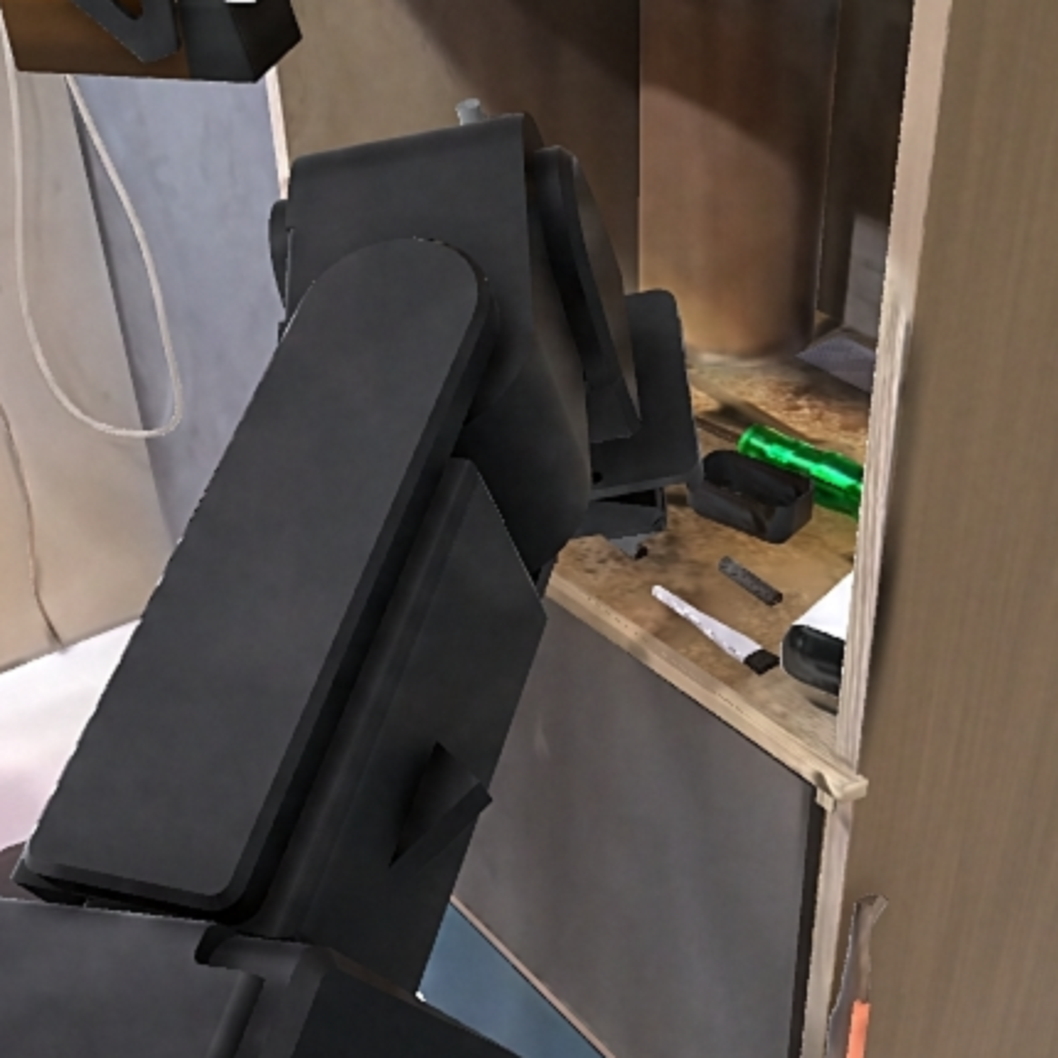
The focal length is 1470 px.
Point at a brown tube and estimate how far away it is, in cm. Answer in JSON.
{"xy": [731, 161], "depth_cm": 76.6}
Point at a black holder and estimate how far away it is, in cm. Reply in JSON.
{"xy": [749, 505], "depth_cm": 67.9}
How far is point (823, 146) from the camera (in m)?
0.792
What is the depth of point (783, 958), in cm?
62.1
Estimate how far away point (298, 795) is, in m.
0.256
